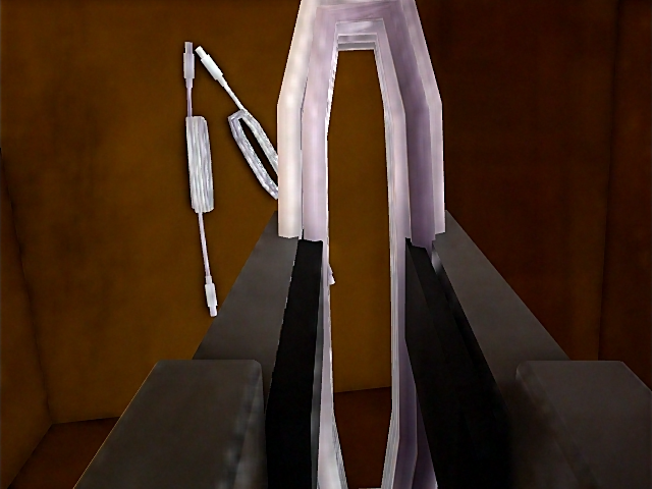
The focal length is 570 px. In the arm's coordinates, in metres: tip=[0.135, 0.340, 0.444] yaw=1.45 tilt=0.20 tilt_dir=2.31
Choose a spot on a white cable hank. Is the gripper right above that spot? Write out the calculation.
White cable hank: pixel (199, 123)
Where the gripper would land: (278, 152)
Offset right in the image ≈ -0.059 m
Offset up in the image ≈ 0.023 m
Image right, in the arm's axes = (cos(yaw), sin(yaw)) = (cos(1.45), sin(1.45)) = (0.121, 0.993)
Image up, in the arm's axes = (-sin(yaw), cos(yaw)) = (-0.993, 0.121)
Move = offset right × image right + offset up × image up = -0.059 × (0.121, 0.993) + 0.023 × (-0.993, 0.121) = (-0.030, -0.056) m
Target = tip + move = (0.135, 0.340) + (-0.030, -0.056) = (0.105, 0.284) m
Length of the move = √((-0.030)² + (-0.056)²) = 0.064 m
Lined up (within 0.02 m)? 0.064 ≥ 0.02, so no
